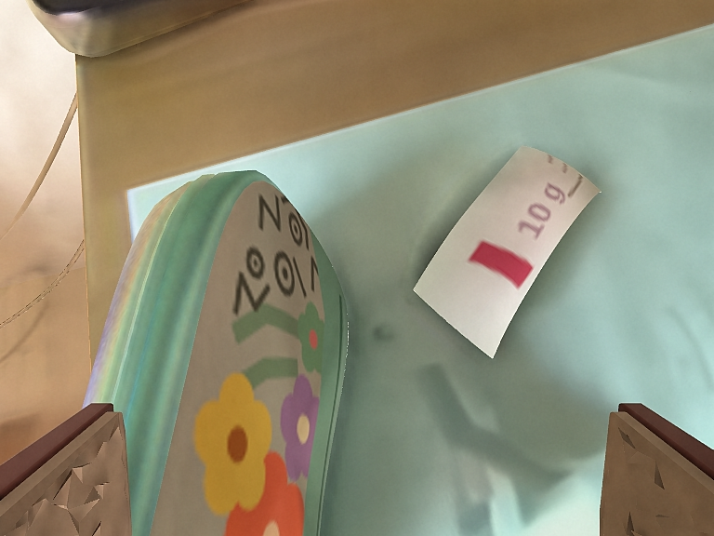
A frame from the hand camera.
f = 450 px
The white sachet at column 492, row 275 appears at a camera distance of 8.9 inches.
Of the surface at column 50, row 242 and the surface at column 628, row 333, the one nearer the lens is the surface at column 628, row 333.
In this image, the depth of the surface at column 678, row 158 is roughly 10.6 inches.
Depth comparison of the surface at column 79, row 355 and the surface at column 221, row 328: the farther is the surface at column 79, row 355.
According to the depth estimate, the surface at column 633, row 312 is 9.5 inches from the camera.
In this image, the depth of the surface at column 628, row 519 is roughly 2.5 inches.
